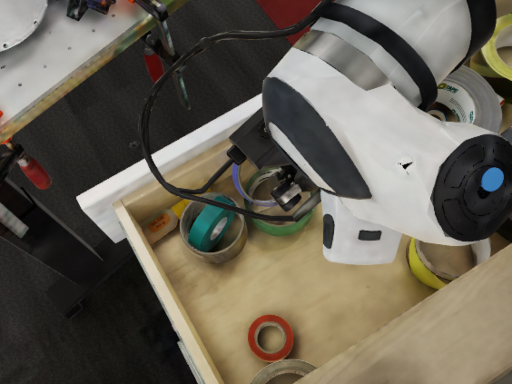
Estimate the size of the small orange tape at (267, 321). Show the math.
Real size ≈ 5.3 cm
Opposite edges: (270, 314), (270, 361)
Size in the image = 361 - 314 = 47 px
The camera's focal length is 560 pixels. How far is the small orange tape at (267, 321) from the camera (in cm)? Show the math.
Depth = focal length · real size / size in the image = 560 · 5.3 / 47 = 63.1 cm
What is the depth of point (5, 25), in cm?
69.8
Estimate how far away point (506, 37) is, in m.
0.77
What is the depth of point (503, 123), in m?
0.75
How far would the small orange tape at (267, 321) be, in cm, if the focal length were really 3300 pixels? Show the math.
Depth = focal length · real size / size in the image = 3300 · 5.3 / 47 = 372.1 cm
